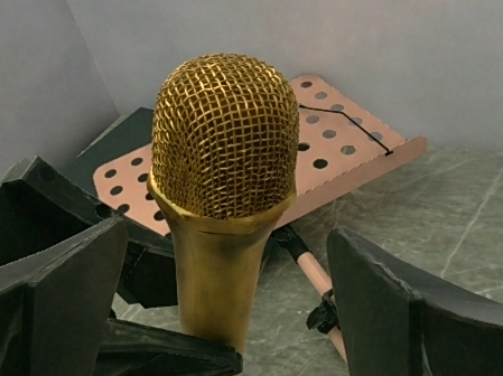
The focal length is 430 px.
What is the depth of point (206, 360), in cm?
18.4
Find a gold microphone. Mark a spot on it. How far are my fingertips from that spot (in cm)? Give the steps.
Where the fingertips would meet: at (223, 215), depth ≈ 14.4 cm
Gold microphone: at (236, 206), depth ≈ 12.1 cm
Forward = object depth - fingertip depth = 12.1 - 14.4 = -2.3 cm
Right of the fingertips ≈ 0.4 cm
Down from the fingertips ≈ -0.5 cm
Straight-line distance = sqrt(forward^2 + right^2 + down^2) = sqrt((-2.3)^2 + 0.4^2 + (-0.5)^2) = 2.4 cm
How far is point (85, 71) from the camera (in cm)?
94.1
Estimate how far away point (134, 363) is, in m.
0.183
